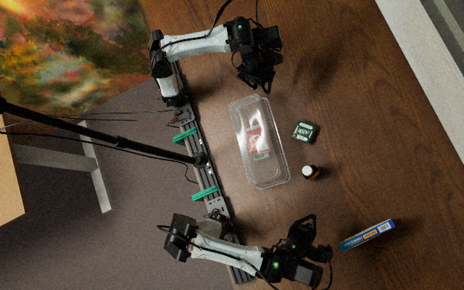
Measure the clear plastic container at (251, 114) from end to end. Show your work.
Real span: about 31.5 cm
Endpoints: (246, 97), (272, 186)
Apparent span = sqrt((272 - 246)^2 + (186 - 97)^2) = 93 px
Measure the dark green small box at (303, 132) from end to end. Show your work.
Real span: about 6.5 cm
Endpoints: (300, 141), (308, 123)
Apparent span = sqrt((308 - 300)^2 + (141 - 123)^2) = 20 px
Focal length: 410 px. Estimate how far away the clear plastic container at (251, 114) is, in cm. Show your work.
Depth = focal length * real span / apparent span = 410 * 31.5 / 93 = 138.9 cm
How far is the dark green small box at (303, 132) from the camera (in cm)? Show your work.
Depth = focal length * real span / apparent span = 410 * 6.5 / 20 = 133.2 cm
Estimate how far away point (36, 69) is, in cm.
208.4
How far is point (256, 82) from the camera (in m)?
1.225
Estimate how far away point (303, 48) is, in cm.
143.7
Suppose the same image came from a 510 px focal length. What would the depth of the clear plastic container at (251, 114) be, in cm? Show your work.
Depth = focal length * real span / apparent span = 510 * 31.5 / 93 = 172.7 cm
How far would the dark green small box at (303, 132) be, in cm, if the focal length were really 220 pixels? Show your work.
Depth = focal length * real span / apparent span = 220 * 6.5 / 20 = 71.5 cm
